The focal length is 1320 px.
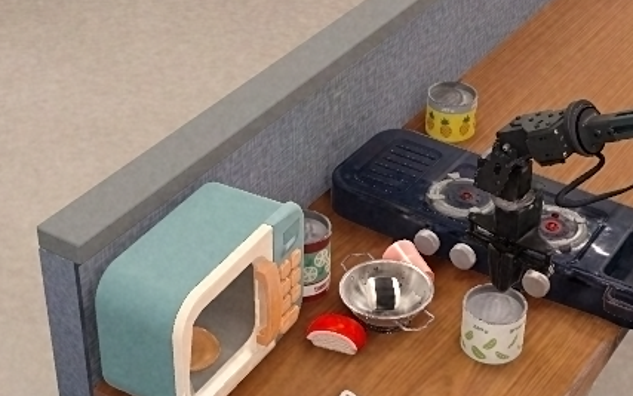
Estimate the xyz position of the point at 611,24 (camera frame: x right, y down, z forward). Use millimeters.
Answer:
(440, -259, 1968)

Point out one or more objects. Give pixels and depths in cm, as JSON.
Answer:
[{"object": "red toy", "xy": [328, 331], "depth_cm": 134.2}, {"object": "silver strainer", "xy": [387, 321], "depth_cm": 135.0}]

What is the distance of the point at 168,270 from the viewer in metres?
1.22

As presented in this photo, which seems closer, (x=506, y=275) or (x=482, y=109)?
(x=506, y=275)

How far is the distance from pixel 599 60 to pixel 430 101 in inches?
13.18

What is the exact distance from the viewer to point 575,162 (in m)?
1.66

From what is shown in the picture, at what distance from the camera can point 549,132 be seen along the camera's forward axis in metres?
1.15

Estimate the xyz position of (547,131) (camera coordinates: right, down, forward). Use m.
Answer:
(0.202, -0.058, 1.151)

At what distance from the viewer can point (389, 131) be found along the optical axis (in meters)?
1.62

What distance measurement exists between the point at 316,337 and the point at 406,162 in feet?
1.01

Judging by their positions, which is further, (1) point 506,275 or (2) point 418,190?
(2) point 418,190

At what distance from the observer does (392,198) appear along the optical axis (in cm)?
150.5

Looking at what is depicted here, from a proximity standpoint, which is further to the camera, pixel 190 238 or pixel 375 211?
pixel 375 211

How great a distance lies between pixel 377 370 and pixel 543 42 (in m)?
0.76

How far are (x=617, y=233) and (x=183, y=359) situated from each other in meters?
0.53

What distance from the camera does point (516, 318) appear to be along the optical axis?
4.369ft

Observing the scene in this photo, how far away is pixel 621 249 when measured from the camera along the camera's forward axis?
1.46m

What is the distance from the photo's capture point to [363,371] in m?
1.33
